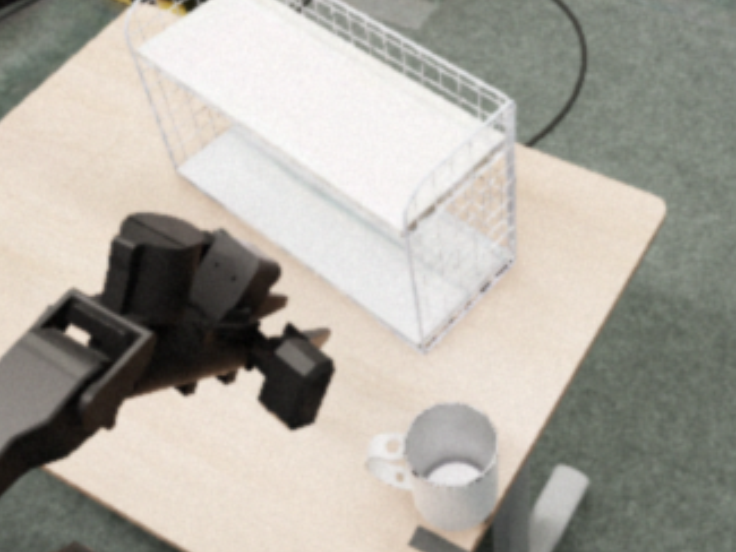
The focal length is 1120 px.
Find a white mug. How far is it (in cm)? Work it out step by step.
Location: (465, 476)
Edge pixels: (408, 428), (495, 498)
Apparent size = √((495 − 408)² + (498 − 428)²) = 112 px
Physical size ≈ 10.6 cm
Distance = focal length × physical size ÷ apparent size = 1120 × 10.6 ÷ 112 = 106.0 cm
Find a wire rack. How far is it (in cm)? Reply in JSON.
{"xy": [377, 170], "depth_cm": 106.1}
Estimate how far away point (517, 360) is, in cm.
115.4
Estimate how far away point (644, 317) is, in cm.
197.6
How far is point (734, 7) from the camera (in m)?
2.505
